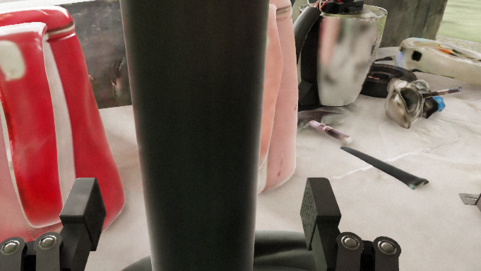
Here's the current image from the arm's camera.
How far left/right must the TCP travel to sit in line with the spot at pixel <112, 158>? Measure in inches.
About 4.9 inches left.

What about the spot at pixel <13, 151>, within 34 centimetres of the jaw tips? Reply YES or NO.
YES.

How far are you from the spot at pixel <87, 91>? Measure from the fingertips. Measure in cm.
My estimate: 32.5 centimetres.

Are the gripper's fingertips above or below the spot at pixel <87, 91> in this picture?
In the picture, the gripper's fingertips are below the spot at pixel <87, 91>.

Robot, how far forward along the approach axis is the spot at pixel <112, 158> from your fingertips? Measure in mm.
267 millimetres from the fingertips.

